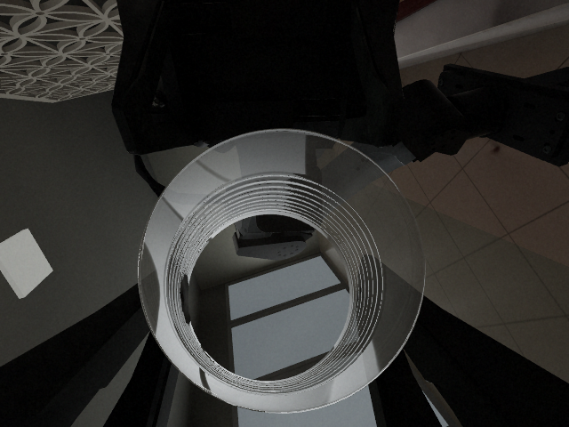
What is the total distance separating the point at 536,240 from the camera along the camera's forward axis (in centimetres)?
153.0

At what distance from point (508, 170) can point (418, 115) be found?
5.263ft

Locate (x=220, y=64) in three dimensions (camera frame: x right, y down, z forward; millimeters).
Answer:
(-32, -73, 144)

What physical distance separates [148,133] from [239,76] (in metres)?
0.077

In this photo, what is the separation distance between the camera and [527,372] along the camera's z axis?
0.159 ft

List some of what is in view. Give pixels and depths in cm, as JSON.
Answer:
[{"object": "clear plastic cup", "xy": [305, 304], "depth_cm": 4.4}]

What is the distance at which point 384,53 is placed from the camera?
0.289 feet

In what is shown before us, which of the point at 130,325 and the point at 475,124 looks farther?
the point at 475,124

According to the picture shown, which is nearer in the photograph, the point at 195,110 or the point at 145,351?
the point at 145,351

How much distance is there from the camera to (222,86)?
0.494ft

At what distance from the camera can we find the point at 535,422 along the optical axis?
1.55 inches

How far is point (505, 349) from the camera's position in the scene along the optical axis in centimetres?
5.4

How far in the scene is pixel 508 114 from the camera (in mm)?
373

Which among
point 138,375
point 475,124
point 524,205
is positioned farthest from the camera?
point 524,205

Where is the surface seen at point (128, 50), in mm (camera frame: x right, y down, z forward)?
(-47, -49, 89)

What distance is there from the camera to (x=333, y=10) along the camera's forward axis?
12.8 centimetres

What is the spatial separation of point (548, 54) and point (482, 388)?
5.720 ft

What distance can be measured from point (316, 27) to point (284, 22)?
14 millimetres
